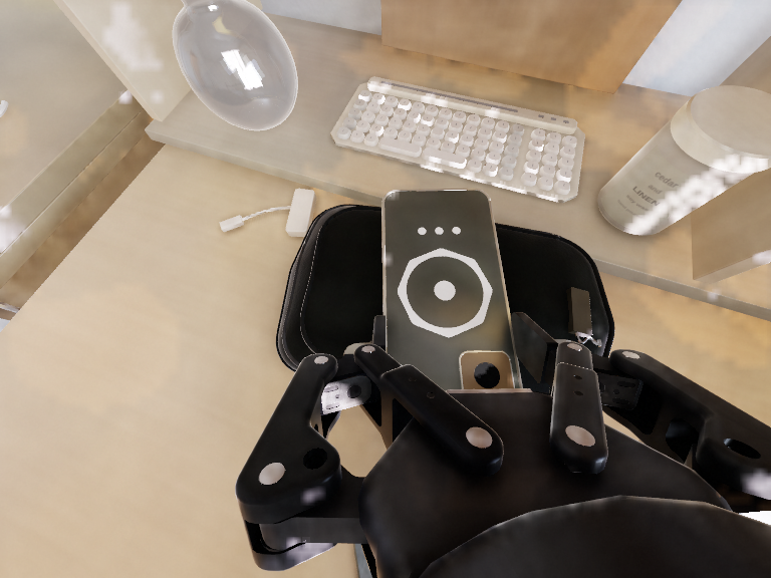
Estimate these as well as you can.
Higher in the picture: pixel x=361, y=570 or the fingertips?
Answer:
the fingertips
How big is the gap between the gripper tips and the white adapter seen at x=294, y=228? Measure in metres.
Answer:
0.197 m
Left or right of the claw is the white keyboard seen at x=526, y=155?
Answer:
right
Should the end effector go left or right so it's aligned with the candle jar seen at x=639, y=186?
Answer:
right
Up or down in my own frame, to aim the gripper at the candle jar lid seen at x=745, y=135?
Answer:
up
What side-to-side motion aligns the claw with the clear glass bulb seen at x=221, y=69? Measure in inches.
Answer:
left: 7.4 in
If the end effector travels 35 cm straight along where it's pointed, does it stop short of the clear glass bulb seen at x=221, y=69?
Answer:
no
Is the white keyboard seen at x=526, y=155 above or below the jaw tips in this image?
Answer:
above
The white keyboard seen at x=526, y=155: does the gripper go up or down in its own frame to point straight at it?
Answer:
up
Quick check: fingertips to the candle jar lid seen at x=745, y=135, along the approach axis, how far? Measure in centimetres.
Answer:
5.7 cm
